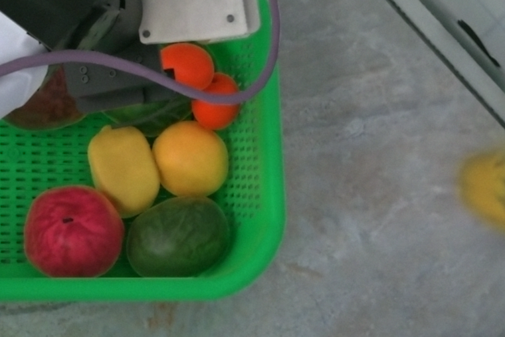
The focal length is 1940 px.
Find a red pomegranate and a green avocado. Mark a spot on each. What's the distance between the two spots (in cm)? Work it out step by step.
Red pomegranate: at (88, 227), depth ≈ 138.0 cm
Green avocado: at (179, 251), depth ≈ 140.3 cm
Difference in the image plane ≈ 6.7 cm
Depth difference = 140.3 − 138.0 = 2.3 cm
Distance = √(difference in the image plane² + depth difference²) = √(6.7² + 2.3²) = 7.1 cm
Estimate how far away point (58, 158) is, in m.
1.47
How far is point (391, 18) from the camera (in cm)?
155.8
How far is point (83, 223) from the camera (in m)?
1.38
